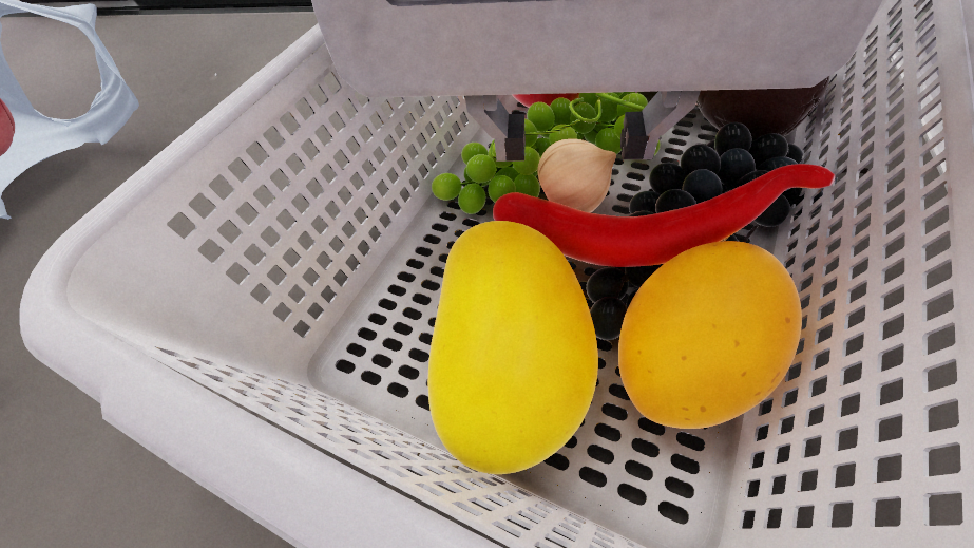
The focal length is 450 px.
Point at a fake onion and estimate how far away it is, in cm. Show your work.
Pixel: (590, 172)
Opposite edges: (539, 161), (609, 184)
Apparent span = √((609 - 539)² + (184 - 161)²) = 74 px
Real span ≈ 3.9 cm
Distance from the camera = focal length × real span / apparent span = 450 × 3.9 / 74 = 23.7 cm
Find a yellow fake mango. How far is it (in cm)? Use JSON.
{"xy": [490, 365], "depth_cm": 15.2}
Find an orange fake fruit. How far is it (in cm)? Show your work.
Pixel: (730, 325)
Opposite edges: (621, 378), (796, 291)
Apparent span = √((796 - 621)² + (378 - 291)²) = 195 px
Real span ≈ 6.7 cm
Distance from the camera = focal length × real span / apparent span = 450 × 6.7 / 195 = 15.5 cm
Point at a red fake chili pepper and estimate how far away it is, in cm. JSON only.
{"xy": [627, 244], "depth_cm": 19.5}
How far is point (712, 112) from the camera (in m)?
0.263
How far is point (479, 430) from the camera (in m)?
0.148
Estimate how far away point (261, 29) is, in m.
0.468
